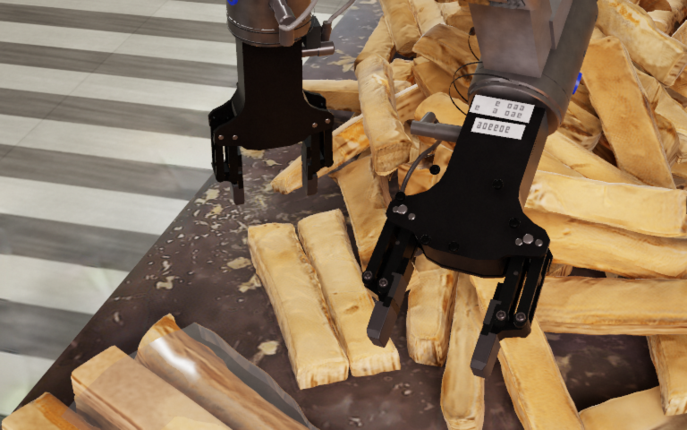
Is the point at (325, 325) at less than 300 millimeters from the camera?
=> no
Looking at this photo, what's the depth of the point at (530, 229)?
=> Its depth is about 508 millimeters.
Do you think the point at (657, 61) or the point at (436, 278) is closer to the camera?
=> the point at (436, 278)
How far off is the point at (648, 261) from whoever took this picture?
=> The point at (648, 261) sits about 673 millimeters away.
What is the distance between the point at (436, 278) and the point at (325, 325), measured point to point?
=> 95 millimeters
